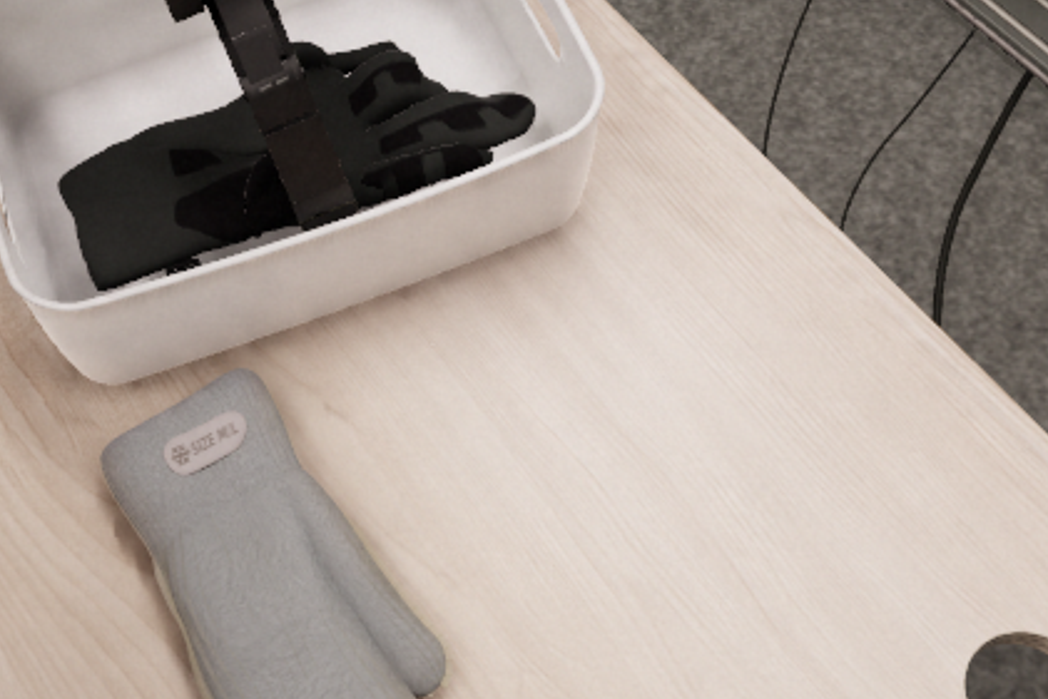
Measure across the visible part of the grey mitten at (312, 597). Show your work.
Real span ≈ 8.9 cm
Endpoints: (189, 659), (382, 562)
Span in the image = √((382 - 189)² + (659 - 562)²) = 216 px
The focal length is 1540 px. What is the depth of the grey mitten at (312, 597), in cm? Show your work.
Depth = focal length · real span / span in the image = 1540 · 8.9 / 216 = 63.5 cm
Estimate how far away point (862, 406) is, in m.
0.675
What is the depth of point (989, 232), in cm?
141.3
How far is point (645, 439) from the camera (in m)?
0.681
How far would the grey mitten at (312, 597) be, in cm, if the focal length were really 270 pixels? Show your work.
Depth = focal length · real span / span in the image = 270 · 8.9 / 216 = 11.1 cm
